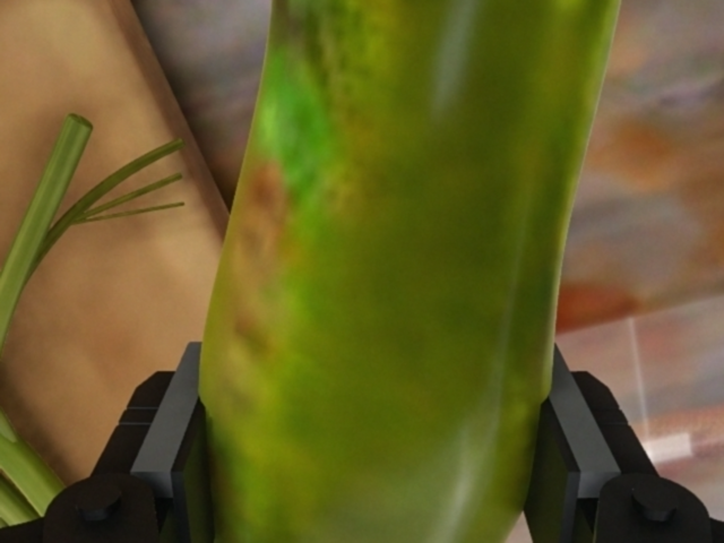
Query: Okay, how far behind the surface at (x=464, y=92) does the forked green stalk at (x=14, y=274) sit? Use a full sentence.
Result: How much farther the forked green stalk at (x=14, y=274) is than the surface at (x=464, y=92) from the camera: 12.4 cm.
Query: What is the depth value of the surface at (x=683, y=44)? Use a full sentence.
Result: The distance from the camera to the surface at (x=683, y=44) is 22.2 cm.
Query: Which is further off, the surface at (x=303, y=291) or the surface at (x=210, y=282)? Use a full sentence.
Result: Of the pair the surface at (x=303, y=291) and the surface at (x=210, y=282), the one farther out is the surface at (x=210, y=282).
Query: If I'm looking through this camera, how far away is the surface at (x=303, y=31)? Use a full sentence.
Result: The distance between the lens and the surface at (x=303, y=31) is 8.5 cm.
